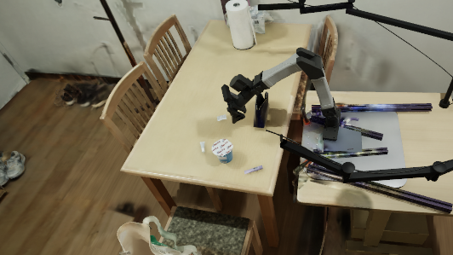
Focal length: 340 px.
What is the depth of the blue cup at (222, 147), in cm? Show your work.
Actual span ≈ 11.1 cm
Edge pixels: (222, 139), (222, 162)
Span in pixels = 162 − 139 = 23 px
Depth = focal length × actual span / span in pixels = 340 × 11.1 / 23 = 164.1 cm
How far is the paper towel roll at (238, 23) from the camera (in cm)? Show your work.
Actual span ≈ 13.9 cm
Edge pixels: (229, 26), (252, 21)
Span in pixels = √((252 − 229)² + (26 − 21)²) = 24 px
Depth = focal length × actual span / span in pixels = 340 × 13.9 / 24 = 196.9 cm
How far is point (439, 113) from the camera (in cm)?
170.4
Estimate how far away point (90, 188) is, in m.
2.48
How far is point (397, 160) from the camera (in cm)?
152.6
